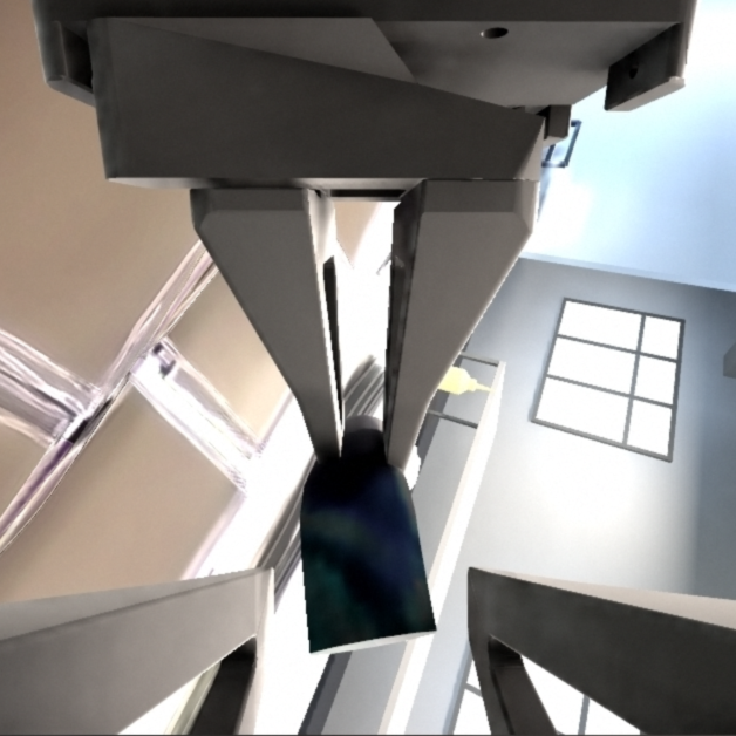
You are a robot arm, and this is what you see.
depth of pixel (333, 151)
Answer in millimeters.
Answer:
69 mm
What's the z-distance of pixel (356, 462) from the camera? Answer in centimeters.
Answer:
10.7 cm
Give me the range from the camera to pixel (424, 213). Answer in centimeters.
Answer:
7.0 cm
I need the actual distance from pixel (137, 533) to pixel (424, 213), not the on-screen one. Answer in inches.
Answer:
15.4 in
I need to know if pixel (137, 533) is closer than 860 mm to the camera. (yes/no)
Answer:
yes
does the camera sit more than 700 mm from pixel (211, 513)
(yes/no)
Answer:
no
